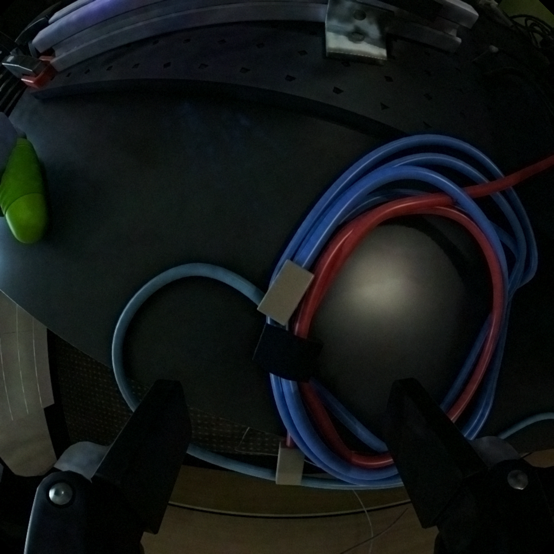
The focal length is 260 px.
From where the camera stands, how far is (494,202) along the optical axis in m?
0.117

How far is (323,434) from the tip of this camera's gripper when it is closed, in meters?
0.038

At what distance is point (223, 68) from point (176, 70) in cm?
2.9

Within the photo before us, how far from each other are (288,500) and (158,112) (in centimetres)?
85.9

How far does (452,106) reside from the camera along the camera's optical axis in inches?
4.28

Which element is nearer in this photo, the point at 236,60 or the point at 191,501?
the point at 236,60

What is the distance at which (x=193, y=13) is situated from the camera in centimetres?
9.9

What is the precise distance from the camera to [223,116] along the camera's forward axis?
0.121 metres

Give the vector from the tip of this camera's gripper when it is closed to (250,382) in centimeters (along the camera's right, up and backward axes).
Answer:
(-1.5, -1.1, -4.1)

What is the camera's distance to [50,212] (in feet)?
0.388

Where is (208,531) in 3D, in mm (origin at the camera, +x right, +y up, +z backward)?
(-167, -621, -412)

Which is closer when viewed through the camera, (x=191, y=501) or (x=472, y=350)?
(x=472, y=350)

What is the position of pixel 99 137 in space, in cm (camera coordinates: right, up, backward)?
(-11.1, 8.7, -12.1)

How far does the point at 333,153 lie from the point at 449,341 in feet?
0.369

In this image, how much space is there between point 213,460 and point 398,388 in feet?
0.317

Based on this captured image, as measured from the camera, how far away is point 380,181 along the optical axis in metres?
0.091

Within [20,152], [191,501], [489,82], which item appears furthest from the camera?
[191,501]

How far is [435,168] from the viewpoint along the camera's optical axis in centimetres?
11.9

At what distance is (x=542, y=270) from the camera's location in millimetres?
114

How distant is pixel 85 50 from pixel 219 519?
0.870 metres

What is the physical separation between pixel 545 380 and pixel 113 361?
0.278 metres

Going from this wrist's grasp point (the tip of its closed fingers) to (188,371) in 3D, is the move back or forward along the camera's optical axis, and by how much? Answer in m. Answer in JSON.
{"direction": "forward", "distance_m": 0.041}

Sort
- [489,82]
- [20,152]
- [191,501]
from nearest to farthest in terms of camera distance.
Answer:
[20,152]
[489,82]
[191,501]

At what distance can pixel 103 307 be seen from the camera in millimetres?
114

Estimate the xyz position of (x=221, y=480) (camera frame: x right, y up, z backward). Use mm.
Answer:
(-175, -638, -637)

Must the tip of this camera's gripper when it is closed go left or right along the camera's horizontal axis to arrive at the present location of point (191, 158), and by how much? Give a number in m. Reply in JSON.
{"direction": "left", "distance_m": 0.046}
